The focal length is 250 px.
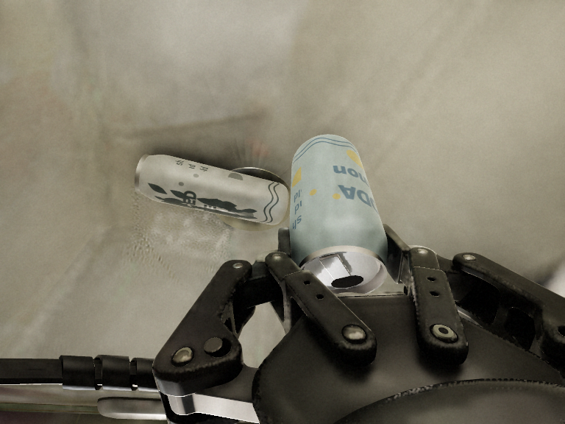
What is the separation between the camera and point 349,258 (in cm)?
13.1

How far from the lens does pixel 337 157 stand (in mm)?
172

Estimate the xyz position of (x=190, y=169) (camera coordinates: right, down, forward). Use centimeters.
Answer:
(-9.4, -4.3, 25.0)

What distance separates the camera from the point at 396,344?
0.073 meters

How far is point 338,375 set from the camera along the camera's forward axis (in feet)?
0.211

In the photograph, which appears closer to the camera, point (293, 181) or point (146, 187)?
point (293, 181)

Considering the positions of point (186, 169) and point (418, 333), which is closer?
point (418, 333)

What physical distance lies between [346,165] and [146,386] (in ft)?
0.514

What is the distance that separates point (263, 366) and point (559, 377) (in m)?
0.076

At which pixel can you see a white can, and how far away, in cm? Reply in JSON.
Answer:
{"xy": [274, 202], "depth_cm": 26.7}

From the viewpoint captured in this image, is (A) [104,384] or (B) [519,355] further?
(A) [104,384]

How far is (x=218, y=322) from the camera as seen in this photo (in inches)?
3.24

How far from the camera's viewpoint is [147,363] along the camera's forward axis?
10.2 cm

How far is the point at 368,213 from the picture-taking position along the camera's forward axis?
0.137 metres

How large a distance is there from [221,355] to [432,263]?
0.306 ft

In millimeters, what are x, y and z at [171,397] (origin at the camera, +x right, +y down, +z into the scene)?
(-31, 52, 69)

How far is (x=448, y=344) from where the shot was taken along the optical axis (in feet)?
0.212

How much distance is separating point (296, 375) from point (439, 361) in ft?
0.125
